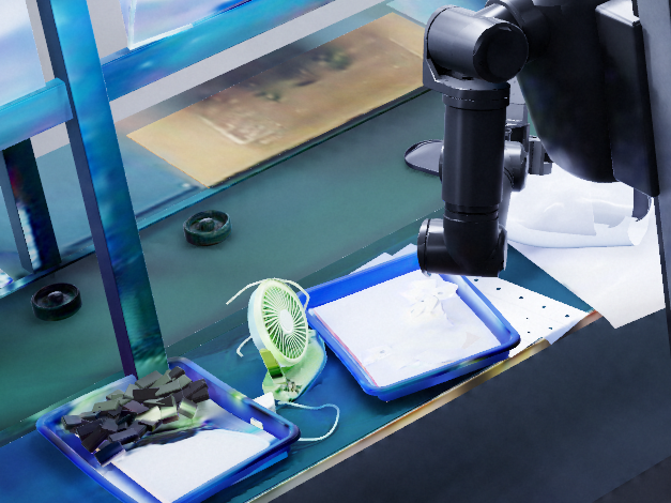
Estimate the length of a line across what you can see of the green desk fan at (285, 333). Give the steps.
Physical span ≈ 18.4 cm
Opposite edges: (273, 278), (300, 396)
Span in the image = √((300 − 273)² + (396 − 278)²) = 121 px
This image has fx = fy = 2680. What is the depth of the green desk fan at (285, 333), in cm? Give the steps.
Depth = focal length × physical span ÷ span in the image = 2680 × 18.4 ÷ 121 = 407.5 cm
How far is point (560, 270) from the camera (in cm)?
426.7
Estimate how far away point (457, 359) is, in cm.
403.6
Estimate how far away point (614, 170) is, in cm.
379.2
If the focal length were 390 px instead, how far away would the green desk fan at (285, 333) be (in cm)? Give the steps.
Depth = focal length × physical span ÷ span in the image = 390 × 18.4 ÷ 121 = 59.3 cm
